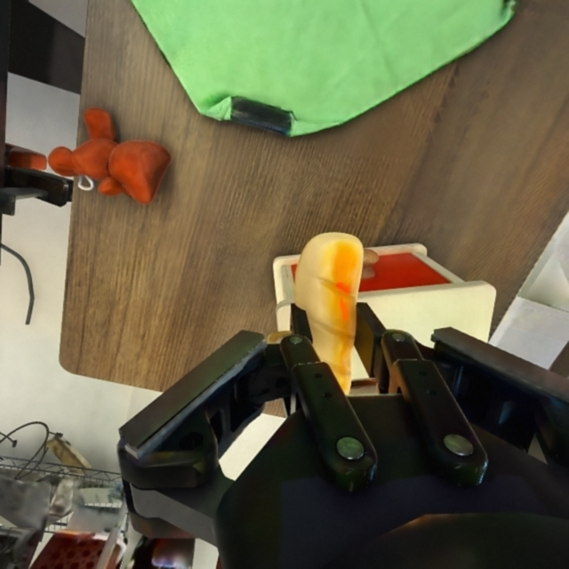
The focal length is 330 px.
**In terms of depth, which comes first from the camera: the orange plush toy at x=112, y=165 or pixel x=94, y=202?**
I'd say the orange plush toy at x=112, y=165.

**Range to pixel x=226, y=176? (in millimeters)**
It's about 288 mm away.

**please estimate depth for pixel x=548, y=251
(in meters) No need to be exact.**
1.08 m.

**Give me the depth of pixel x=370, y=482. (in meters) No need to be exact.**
Around 0.07 m.

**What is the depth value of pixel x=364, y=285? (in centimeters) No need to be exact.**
Depth: 25 cm.

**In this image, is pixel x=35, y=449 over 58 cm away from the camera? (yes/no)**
Yes.

